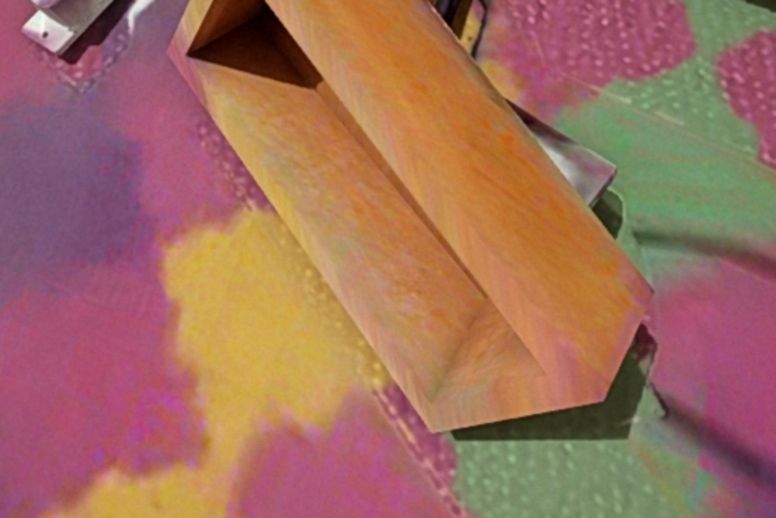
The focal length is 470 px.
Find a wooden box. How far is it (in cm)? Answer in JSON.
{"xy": [498, 299], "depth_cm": 12.3}
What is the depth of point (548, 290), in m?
0.122
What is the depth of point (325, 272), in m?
0.171
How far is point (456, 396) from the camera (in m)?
0.148
